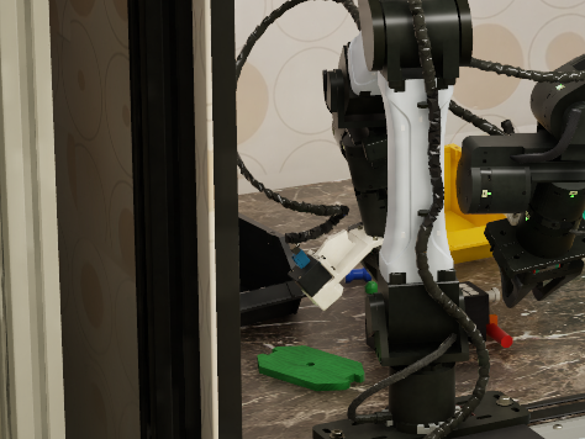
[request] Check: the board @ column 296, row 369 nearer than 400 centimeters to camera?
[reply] yes
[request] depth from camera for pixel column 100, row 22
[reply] 267 centimeters
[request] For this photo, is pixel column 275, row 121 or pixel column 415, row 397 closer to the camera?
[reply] pixel column 415, row 397
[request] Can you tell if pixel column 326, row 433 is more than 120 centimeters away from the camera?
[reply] yes
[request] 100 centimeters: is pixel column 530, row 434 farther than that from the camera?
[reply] yes
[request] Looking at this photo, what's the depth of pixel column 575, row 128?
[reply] 299 centimeters
